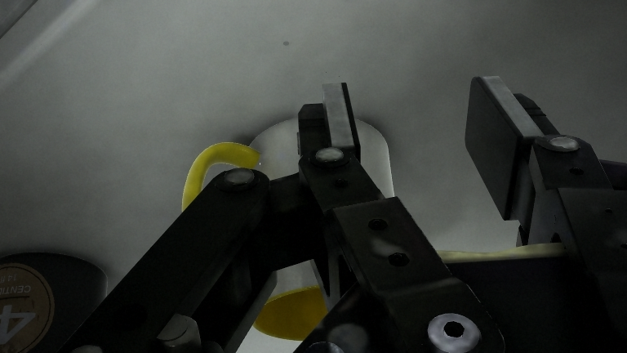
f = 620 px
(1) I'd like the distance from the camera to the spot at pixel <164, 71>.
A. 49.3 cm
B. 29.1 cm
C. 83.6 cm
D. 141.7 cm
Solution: B.
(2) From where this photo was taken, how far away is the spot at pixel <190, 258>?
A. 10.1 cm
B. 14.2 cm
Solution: A.
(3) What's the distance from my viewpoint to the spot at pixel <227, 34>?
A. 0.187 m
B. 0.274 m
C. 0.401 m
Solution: B.
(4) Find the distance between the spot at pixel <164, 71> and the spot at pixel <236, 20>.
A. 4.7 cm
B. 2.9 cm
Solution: A.
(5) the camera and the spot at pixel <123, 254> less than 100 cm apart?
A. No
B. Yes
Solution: B.
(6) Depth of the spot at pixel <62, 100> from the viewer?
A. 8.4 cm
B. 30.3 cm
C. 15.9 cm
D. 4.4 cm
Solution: B.
